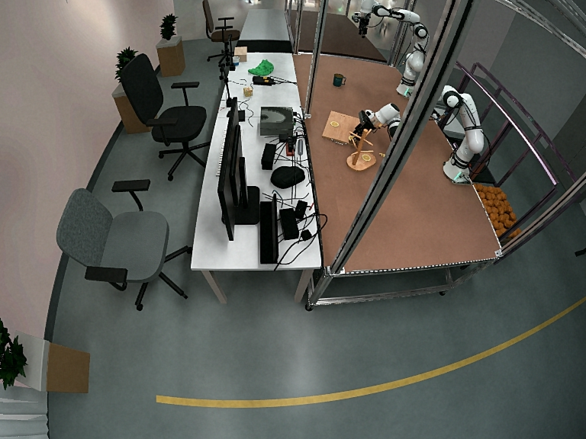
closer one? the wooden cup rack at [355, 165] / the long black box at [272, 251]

The long black box

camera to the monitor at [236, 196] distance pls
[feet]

About 3 ft

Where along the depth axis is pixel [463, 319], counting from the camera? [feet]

About 6 ft

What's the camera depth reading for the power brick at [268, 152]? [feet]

About 5 ft

